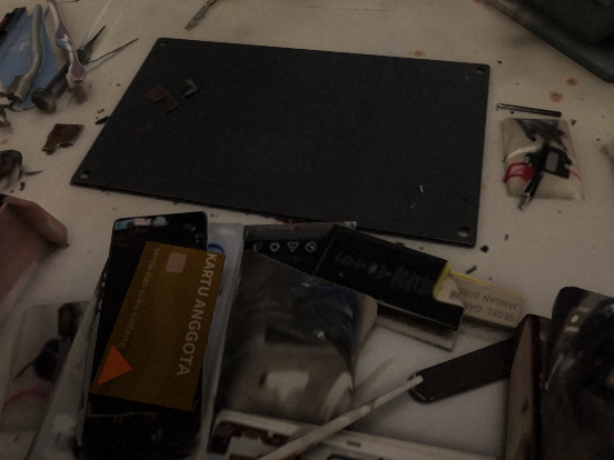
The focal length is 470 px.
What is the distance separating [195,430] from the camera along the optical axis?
8.88 inches

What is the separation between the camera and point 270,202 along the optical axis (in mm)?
357

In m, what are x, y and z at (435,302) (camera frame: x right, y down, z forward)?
(0.080, 0.046, 0.289)

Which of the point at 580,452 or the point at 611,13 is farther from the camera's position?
the point at 611,13

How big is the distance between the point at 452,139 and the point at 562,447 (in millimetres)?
240

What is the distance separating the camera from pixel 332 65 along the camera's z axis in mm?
441

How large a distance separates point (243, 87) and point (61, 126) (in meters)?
0.166

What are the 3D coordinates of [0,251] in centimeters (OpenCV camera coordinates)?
(-20.3, 1.5, 30.8)

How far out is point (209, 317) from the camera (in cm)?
25.6

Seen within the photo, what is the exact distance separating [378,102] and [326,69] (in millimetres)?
65

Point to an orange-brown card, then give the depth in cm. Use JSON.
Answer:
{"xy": [171, 306], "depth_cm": 26.2}

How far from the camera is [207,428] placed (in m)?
0.236

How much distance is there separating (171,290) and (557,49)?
0.395 meters

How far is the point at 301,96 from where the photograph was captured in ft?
1.379

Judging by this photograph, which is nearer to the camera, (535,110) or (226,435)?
(226,435)

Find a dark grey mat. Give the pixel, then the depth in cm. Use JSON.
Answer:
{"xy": [328, 168], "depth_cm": 37.1}

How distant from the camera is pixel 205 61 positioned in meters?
0.459

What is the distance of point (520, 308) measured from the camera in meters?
0.287

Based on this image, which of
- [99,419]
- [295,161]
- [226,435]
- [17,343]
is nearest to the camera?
[99,419]
